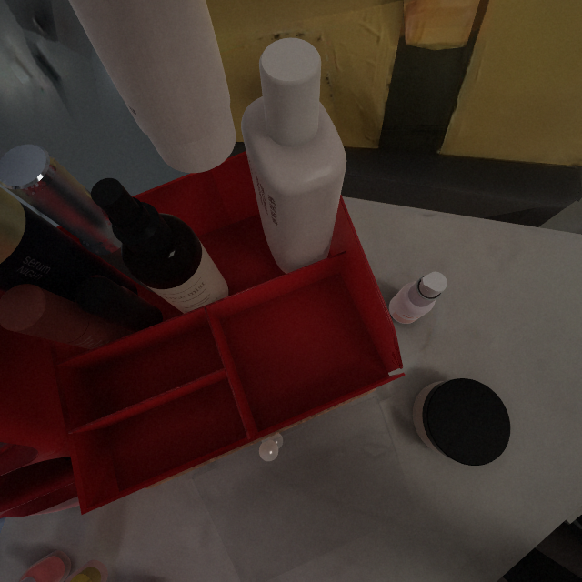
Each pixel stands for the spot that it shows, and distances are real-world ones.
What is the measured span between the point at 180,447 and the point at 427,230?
0.383 meters

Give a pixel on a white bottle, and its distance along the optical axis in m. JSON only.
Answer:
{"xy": [295, 234], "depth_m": 0.211}

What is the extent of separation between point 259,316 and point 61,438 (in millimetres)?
154

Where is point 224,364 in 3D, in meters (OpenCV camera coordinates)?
(-0.045, 0.049, 0.229)

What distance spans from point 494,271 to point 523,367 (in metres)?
0.120

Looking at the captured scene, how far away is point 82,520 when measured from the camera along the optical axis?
1.185ft

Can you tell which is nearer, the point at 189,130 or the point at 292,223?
the point at 189,130

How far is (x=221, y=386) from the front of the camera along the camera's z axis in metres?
0.265

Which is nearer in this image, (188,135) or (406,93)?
(188,135)

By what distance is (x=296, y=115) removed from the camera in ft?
0.486

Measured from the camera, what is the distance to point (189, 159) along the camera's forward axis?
148 mm

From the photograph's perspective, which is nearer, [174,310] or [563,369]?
[174,310]

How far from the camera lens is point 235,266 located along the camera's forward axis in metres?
0.294

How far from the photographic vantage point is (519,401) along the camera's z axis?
386 millimetres

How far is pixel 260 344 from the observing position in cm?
27.4

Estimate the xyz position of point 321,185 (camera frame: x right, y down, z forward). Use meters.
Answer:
(0.015, -0.053, 0.170)

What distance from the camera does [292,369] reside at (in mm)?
267

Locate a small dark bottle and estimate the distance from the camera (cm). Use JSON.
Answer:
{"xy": [117, 313], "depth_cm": 22.1}

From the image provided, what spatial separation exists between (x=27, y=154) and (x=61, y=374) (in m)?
0.148
